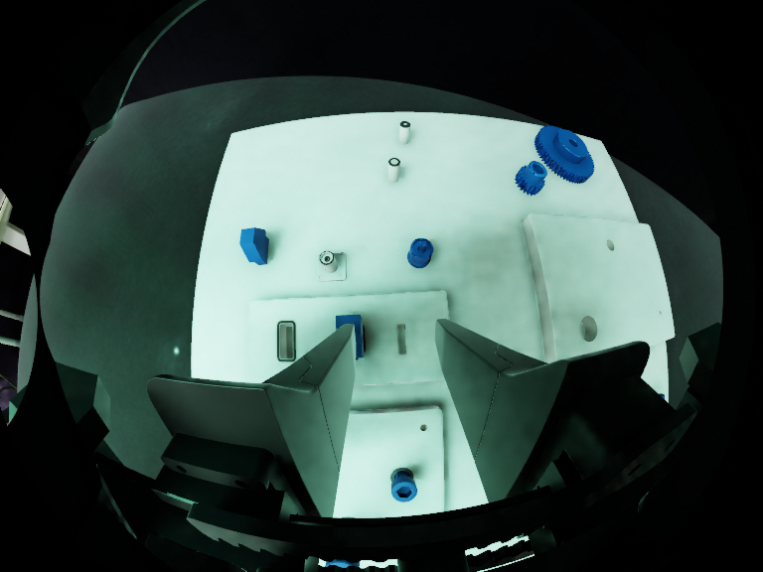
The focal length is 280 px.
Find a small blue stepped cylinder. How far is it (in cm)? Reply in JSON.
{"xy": [421, 256], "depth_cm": 15.4}
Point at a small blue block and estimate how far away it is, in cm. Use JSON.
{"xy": [254, 238], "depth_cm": 14.5}
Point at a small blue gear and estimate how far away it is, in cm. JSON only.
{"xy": [536, 175], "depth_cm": 16.3}
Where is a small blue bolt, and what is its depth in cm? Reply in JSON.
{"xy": [403, 495], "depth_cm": 11.0}
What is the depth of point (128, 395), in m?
0.145
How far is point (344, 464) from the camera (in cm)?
12.8
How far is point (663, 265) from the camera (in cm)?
17.5
